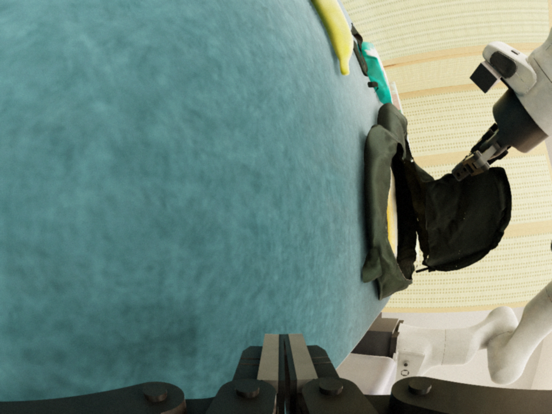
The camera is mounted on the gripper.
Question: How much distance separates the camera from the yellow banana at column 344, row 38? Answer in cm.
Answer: 28.8 centimetres

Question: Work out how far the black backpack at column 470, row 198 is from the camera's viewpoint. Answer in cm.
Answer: 32.0 centimetres

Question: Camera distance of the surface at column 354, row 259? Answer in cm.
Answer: 28.3 centimetres

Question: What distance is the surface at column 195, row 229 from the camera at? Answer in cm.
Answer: 10.2 centimetres

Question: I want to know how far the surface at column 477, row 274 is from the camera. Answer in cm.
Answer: 112.4 centimetres

